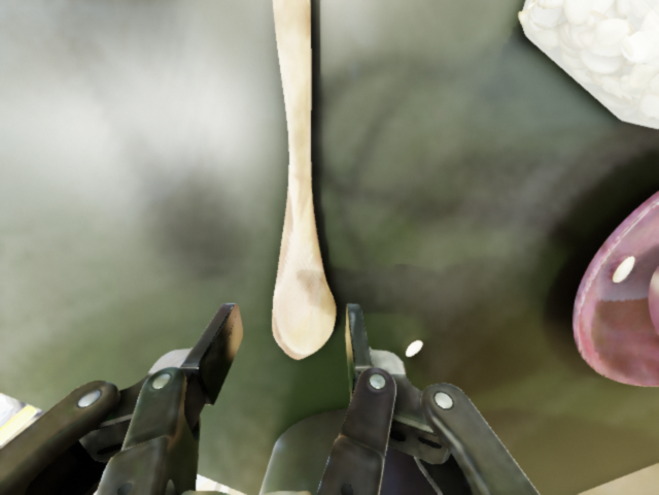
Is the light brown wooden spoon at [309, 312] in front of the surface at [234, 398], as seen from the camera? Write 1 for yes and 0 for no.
1
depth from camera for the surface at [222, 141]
about 5.6 inches
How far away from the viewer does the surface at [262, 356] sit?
about 8.3 inches
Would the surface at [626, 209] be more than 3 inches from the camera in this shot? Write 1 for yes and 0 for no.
1
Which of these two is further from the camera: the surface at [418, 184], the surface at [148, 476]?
the surface at [418, 184]
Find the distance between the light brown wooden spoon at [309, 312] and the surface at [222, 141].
about 5.1 inches
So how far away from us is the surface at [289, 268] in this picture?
about 6.4 inches
